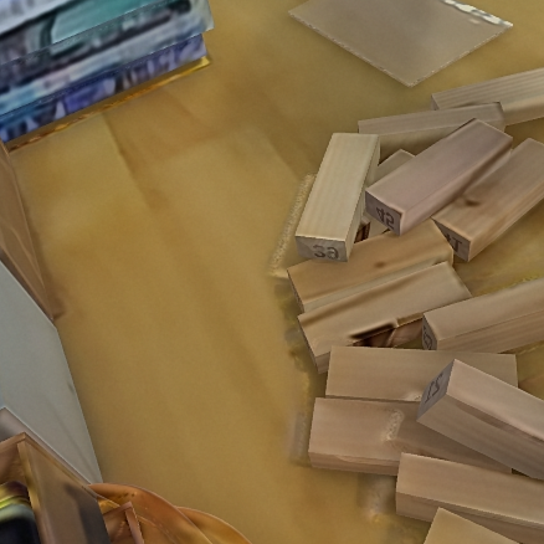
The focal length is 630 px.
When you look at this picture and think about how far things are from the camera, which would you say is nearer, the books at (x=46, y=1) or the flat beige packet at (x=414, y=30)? The books is closer to the camera.
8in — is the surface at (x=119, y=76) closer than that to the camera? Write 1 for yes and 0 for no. 0
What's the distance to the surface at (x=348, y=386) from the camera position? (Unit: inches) Maybe 9.1in.
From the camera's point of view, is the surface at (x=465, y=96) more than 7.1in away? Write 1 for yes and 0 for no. 1
